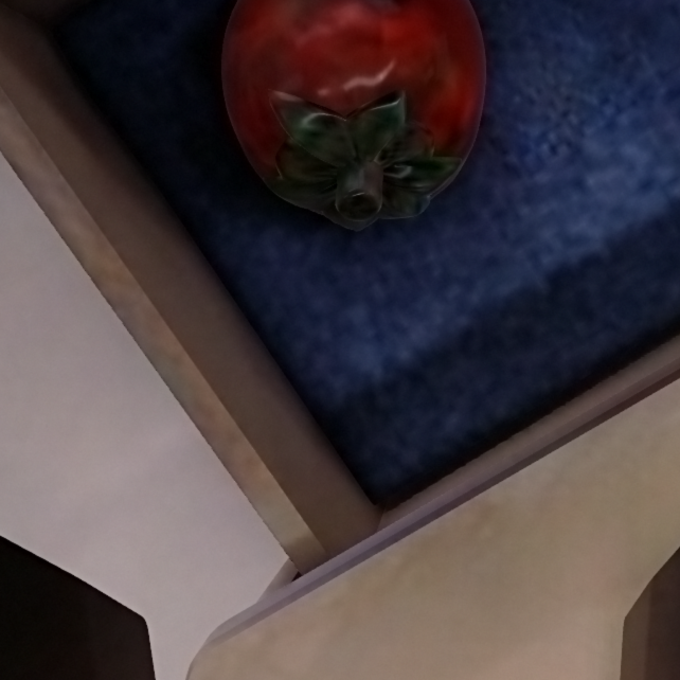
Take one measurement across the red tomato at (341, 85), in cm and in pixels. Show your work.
Actual size ≈ 3.9 cm
Edge pixels: (229, 115), (483, 48)
Apparent size = √((483 − 229)² + (115 − 48)²) = 263 px
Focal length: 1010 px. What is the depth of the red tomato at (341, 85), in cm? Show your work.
Depth = focal length × actual size / apparent size = 1010 × 3.9 / 263 = 15.0 cm
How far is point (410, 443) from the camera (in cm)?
18.8
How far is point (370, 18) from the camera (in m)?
0.138
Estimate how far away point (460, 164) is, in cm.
15.8
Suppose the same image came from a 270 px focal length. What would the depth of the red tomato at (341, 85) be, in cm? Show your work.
Depth = focal length × actual size / apparent size = 270 × 3.9 / 263 = 4.0 cm
